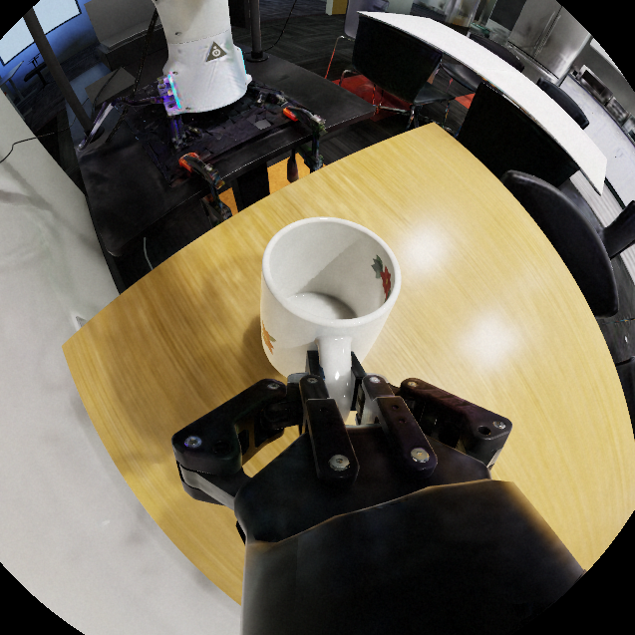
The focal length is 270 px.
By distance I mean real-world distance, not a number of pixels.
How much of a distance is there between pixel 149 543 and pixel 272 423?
46.5cm

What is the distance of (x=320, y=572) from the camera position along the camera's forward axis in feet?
0.096

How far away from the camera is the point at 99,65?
0.510 m

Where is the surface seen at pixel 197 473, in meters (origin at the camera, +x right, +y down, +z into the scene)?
(-0.037, 0.050, 0.072)

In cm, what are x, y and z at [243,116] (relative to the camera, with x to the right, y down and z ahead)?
(-13.4, -38.0, 40.3)

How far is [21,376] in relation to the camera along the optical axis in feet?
0.819

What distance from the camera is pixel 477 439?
8.4 centimetres

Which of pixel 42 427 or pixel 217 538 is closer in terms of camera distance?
pixel 217 538

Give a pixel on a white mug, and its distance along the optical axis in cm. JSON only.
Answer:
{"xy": [309, 306], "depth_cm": 26.3}

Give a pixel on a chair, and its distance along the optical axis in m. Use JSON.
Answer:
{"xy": [401, 53], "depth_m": 0.707}

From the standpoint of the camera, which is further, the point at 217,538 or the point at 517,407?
the point at 517,407

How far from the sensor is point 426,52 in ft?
2.122

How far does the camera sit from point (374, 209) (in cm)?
34.1

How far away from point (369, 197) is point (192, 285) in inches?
10.10

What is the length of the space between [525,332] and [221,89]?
2.052 feet

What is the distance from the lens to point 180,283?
28.6 centimetres

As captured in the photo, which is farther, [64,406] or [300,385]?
[64,406]

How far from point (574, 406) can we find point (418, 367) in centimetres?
34.6

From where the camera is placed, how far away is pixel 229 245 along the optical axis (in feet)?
0.999
